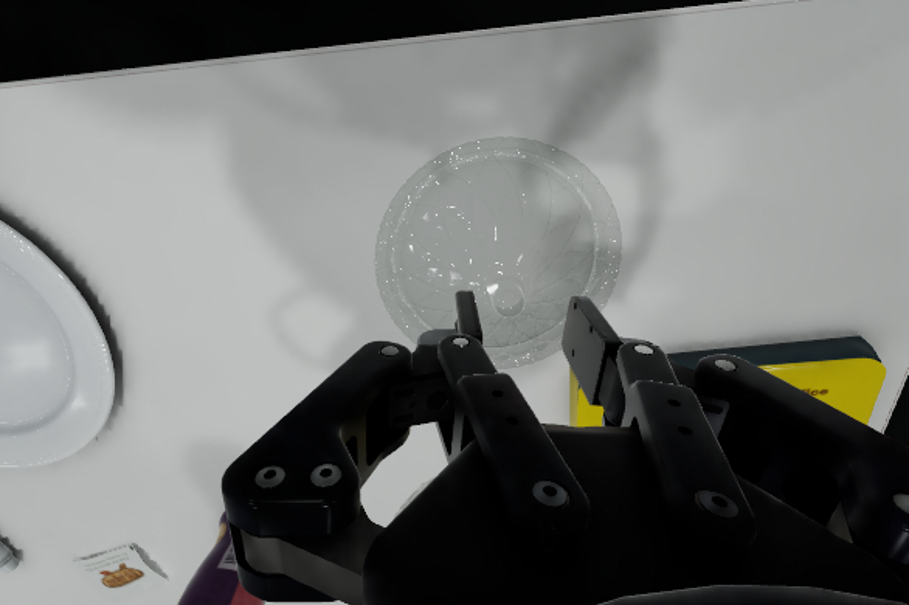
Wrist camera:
Q: whats the distance gripper tips -> the surface at column 222, row 207
A: 16.4 cm
Q: whats the distance gripper tips -> the surface at column 846, row 380
A: 21.2 cm
Q: whats the distance gripper tips -> the surface at column 632, row 103
A: 12.3 cm
